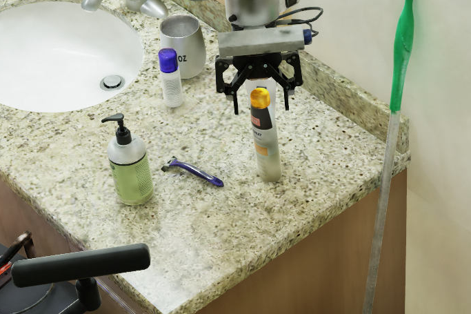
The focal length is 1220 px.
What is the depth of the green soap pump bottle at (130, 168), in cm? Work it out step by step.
Actual size ~ 6.7 cm
Endpoints: (111, 173), (149, 165)
Apparent size = sqrt((149 - 111)**2 + (173 - 165)**2) = 39 px
Depth = focal length * actual size / apparent size = 1220 * 6.7 / 39 = 209.6 cm
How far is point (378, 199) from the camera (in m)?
2.228
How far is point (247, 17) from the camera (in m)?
1.970
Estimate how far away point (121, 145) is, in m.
2.096
